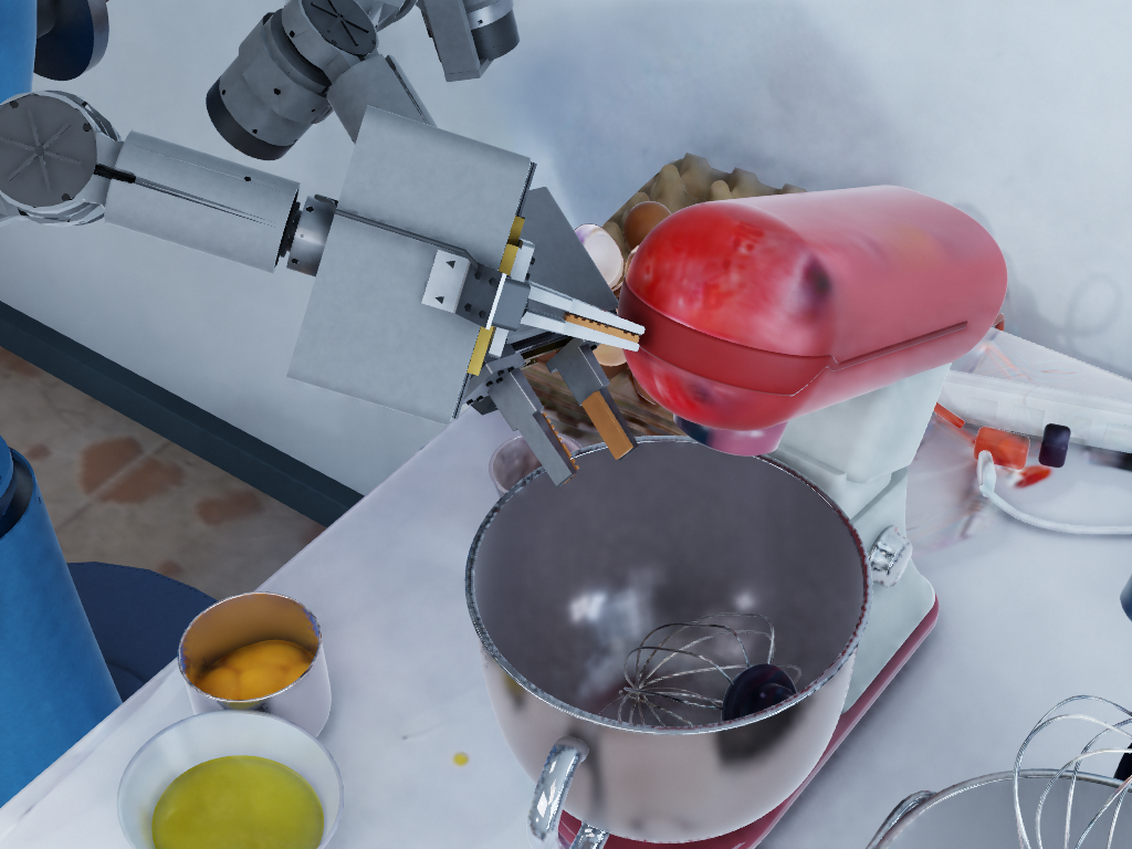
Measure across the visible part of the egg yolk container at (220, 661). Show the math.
True size ≈ 9.7 cm
Edge pixels: (179, 643), (327, 670)
Apparent size = √((327 − 179)² + (670 − 643)²) = 150 px
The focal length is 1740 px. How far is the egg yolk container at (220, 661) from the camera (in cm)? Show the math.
Depth = focal length × true size ÷ apparent size = 1740 × 9.7 ÷ 150 = 112.5 cm
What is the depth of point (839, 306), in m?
0.871
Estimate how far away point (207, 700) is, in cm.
108.8
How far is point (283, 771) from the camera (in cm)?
108.6
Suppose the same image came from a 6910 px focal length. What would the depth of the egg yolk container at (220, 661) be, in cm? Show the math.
Depth = focal length × true size ÷ apparent size = 6910 × 9.7 ÷ 150 = 446.8 cm
